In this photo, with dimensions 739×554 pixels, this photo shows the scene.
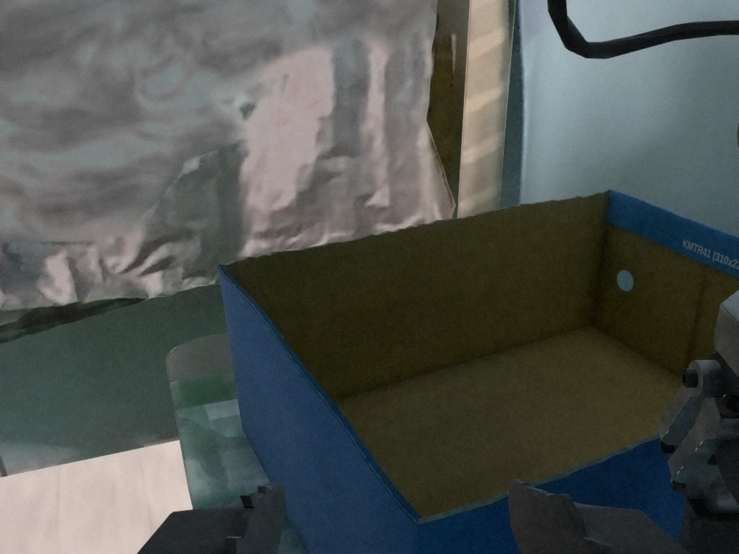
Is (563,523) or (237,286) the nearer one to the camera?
(563,523)

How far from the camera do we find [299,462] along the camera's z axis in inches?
13.26

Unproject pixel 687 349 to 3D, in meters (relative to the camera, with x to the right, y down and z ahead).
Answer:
(0.226, 0.052, 0.498)

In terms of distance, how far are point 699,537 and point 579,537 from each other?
0.159m

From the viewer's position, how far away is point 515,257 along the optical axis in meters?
0.521

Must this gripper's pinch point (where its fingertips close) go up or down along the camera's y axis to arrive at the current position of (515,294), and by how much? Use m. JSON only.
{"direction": "up", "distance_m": 0.029}

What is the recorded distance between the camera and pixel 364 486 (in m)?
0.261

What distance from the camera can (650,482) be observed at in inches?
10.82

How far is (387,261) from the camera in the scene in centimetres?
46.4

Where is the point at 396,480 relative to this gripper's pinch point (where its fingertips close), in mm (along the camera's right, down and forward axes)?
(11, 76, 274)

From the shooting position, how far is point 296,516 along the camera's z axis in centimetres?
36.4

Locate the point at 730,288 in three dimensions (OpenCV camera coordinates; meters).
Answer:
(0.236, 0.008, 0.458)

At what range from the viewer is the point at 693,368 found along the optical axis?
0.644 ft

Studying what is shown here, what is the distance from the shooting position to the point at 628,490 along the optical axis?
0.270m

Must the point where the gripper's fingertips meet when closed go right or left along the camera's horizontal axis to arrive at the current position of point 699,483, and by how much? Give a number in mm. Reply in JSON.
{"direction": "right", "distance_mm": 96}

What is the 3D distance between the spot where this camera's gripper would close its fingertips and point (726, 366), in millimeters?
110

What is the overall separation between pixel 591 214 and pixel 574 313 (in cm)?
8.3

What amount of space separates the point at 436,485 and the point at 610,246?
0.826 feet

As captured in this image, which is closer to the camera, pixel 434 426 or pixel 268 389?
pixel 268 389

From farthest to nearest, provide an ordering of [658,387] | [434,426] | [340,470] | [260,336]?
1. [658,387]
2. [434,426]
3. [260,336]
4. [340,470]

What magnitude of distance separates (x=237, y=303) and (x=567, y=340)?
11.47 inches

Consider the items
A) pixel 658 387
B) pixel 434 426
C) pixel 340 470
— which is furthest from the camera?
pixel 658 387

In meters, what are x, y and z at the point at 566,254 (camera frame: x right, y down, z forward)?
(0.151, -0.017, 0.540)

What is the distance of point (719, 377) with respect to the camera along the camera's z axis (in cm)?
19.2

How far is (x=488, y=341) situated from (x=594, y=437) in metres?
0.115

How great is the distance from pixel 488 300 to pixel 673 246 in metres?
0.134

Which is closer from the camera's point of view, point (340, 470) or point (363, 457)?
point (363, 457)
